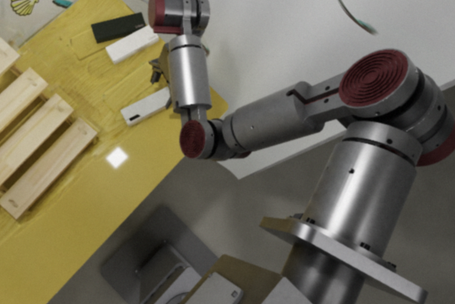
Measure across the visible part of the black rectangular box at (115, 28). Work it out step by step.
Real size ≈ 15.9 cm
Edges: (93, 34), (144, 21)
Size in pixels = √((144 - 93)² + (34 - 21)²) = 53 px
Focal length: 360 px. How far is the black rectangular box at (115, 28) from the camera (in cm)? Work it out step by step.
Depth = focal length · real size / size in pixels = 360 · 15.9 / 53 = 108.0 cm
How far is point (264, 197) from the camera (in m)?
1.80
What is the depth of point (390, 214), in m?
0.42
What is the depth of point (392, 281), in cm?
37.4
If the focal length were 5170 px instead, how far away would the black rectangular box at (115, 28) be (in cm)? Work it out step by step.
Depth = focal length · real size / size in pixels = 5170 · 15.9 / 53 = 1551.0 cm
